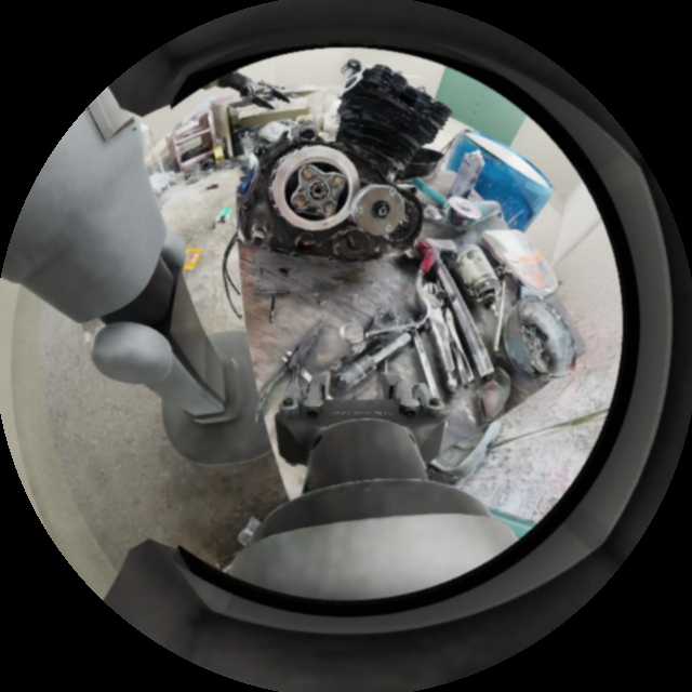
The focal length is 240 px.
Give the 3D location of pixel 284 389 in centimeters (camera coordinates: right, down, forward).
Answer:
(-9.4, 6.7, 36.1)

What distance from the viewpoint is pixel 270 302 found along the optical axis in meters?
0.422

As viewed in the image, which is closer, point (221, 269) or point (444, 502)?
point (444, 502)

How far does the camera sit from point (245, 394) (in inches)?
32.75

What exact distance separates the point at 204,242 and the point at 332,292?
5.011 ft

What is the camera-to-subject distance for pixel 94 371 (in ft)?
3.195

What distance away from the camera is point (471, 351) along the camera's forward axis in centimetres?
41.9

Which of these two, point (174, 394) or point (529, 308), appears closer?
point (529, 308)

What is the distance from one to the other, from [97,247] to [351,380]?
36.4 cm

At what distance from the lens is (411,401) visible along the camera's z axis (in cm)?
12.6

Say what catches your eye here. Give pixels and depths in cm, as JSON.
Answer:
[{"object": "spray can", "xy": [470, 165], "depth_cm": 50.2}, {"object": "starter motor", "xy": [483, 276], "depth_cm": 42.2}, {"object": "rounded package", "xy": [509, 247], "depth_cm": 52.4}, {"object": "motorcycle engine", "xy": [347, 175], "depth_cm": 25.9}]

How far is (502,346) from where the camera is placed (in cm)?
43.2

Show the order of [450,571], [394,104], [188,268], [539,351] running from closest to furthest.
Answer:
[450,571], [394,104], [539,351], [188,268]

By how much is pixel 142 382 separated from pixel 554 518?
1.527 ft

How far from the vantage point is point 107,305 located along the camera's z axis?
0.193 meters

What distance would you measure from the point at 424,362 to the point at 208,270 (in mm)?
1486

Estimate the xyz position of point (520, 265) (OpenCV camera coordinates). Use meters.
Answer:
(0.475, -0.219, 0.516)

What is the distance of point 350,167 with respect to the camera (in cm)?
24.8
